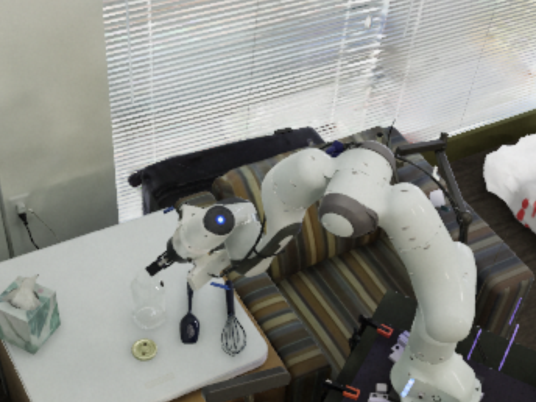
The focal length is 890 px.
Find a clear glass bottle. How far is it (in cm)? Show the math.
Location: (144, 304)
Endpoints: (130, 297), (164, 297)
Span in pixels = 164 - 130 = 34 px
Physical span ≈ 8.5 cm
Depth = focal length × physical span / span in pixels = 890 × 8.5 / 34 = 222.5 cm
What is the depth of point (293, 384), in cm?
238.7
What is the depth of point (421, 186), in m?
2.909
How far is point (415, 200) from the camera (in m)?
1.726
